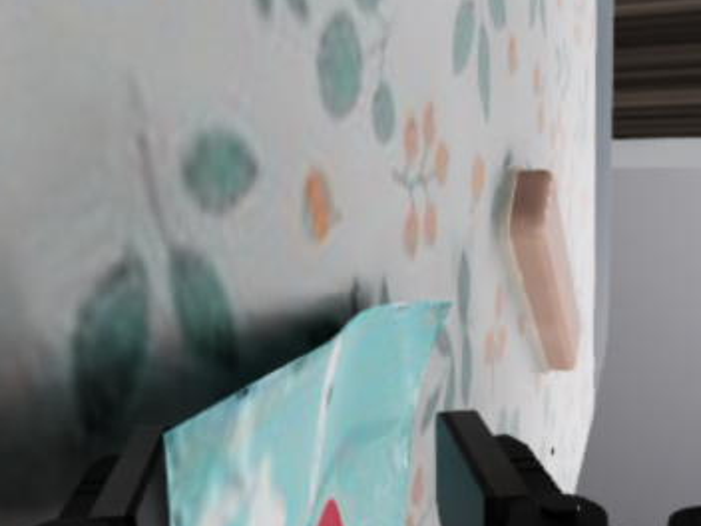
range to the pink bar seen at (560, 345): 550 millimetres
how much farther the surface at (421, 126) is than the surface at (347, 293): 62 millimetres
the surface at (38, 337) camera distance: 135 millimetres
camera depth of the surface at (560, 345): 550 millimetres
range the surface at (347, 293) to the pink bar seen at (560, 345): 324 millimetres
